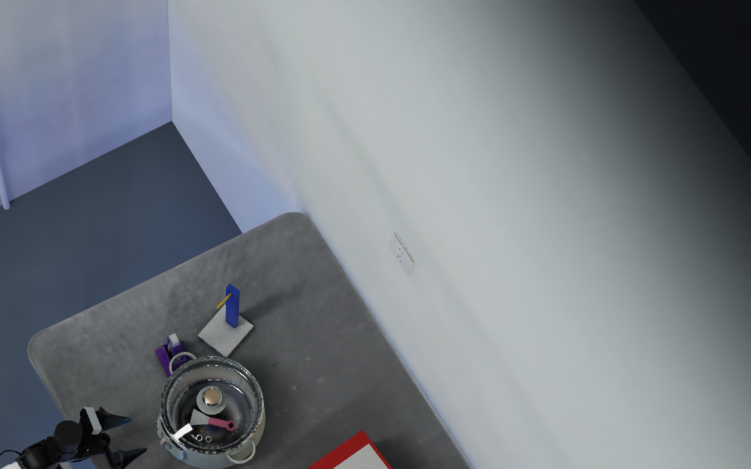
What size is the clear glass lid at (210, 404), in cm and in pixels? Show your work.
Real size ≈ 23.6 cm
Endpoints: (176, 440), (246, 369)
Apparent size = sqrt((246 - 176)^2 + (440 - 369)^2) = 100 px
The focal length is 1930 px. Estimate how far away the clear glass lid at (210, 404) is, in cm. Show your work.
Depth = focal length * real size / apparent size = 1930 * 23.6 / 100 = 455.5 cm
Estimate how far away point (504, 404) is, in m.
4.161
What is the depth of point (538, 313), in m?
3.694
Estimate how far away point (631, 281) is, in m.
3.217
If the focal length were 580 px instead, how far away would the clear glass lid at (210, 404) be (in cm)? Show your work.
Depth = focal length * real size / apparent size = 580 * 23.6 / 100 = 136.9 cm
